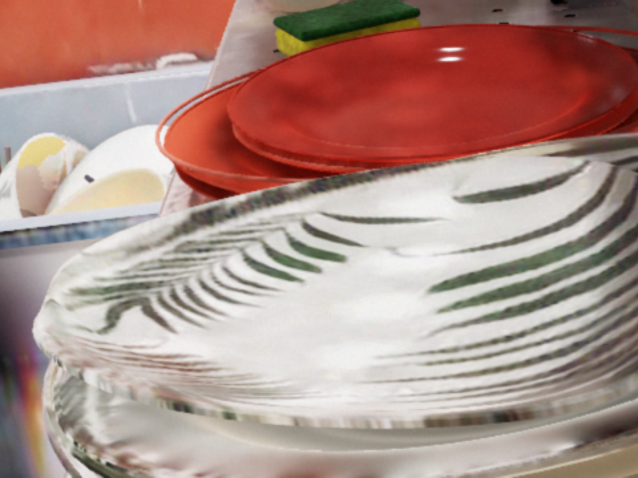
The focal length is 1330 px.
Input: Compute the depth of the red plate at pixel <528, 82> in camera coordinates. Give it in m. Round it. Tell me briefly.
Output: Looks like 0.65 m.
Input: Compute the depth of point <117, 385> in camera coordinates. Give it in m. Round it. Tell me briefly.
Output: Looks like 0.34 m.
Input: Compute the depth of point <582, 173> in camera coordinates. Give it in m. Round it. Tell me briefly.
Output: Looks like 0.45 m.
